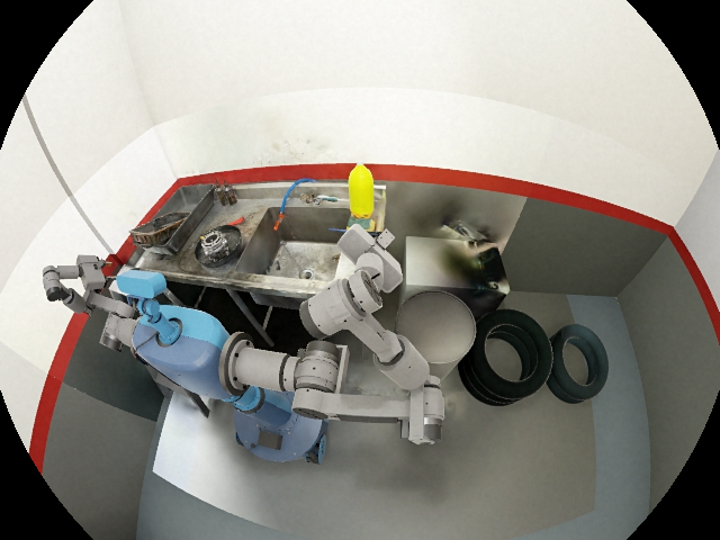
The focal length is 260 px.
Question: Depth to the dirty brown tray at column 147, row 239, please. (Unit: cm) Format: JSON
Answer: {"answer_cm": 106.2}

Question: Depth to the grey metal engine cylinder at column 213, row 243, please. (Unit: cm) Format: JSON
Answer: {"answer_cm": 107.6}

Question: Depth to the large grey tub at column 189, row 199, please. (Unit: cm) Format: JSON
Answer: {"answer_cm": 152.2}

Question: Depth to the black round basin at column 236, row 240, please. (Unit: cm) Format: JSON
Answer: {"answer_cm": 123.8}

